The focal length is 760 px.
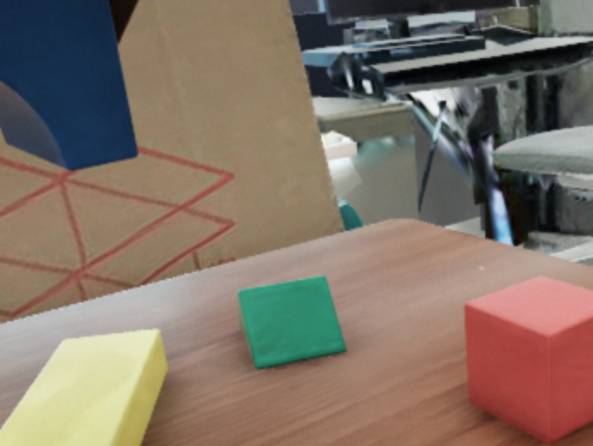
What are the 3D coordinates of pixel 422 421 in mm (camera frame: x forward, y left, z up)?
(192, -33, -52)

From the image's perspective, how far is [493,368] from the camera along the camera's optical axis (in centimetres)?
18.4

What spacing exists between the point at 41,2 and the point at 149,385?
128 millimetres

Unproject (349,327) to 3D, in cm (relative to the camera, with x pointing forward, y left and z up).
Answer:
(26.1, -1.8, -3.6)

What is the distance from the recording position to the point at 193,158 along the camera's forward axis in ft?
1.23

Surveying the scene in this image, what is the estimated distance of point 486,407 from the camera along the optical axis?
0.19 m

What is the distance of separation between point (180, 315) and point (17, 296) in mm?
83

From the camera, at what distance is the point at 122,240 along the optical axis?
35.5cm

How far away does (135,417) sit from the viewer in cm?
19.8

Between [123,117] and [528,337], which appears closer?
[123,117]

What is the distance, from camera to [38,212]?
342 mm

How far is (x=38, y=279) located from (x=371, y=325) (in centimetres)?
15.5

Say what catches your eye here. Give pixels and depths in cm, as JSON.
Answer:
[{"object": "green triangular block", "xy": [293, 322], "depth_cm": 24.3}, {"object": "red cube", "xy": [552, 357], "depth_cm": 16.6}, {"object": "yellow flat block", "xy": [82, 390], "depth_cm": 20.4}, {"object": "blue arch block", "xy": [62, 79], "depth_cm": 11.8}]

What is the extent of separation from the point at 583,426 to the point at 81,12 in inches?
5.62

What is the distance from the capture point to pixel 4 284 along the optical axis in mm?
333

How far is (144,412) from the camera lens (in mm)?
208
